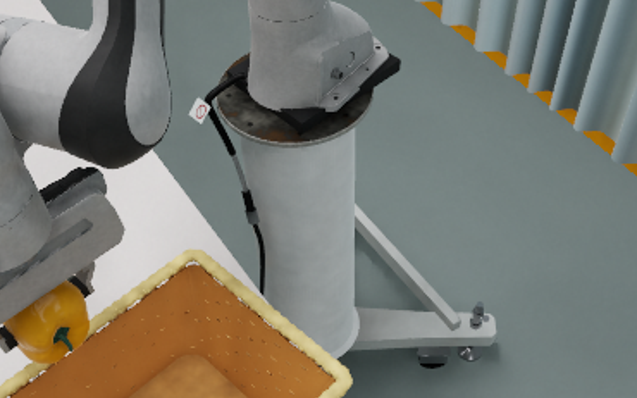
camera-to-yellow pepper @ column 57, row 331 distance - 71.4 cm
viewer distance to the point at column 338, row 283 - 146.7 cm
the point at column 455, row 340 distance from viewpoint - 166.2 cm
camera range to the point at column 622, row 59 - 204.9 cm
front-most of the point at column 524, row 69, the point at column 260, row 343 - the point at column 260, row 343
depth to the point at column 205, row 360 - 88.1 cm
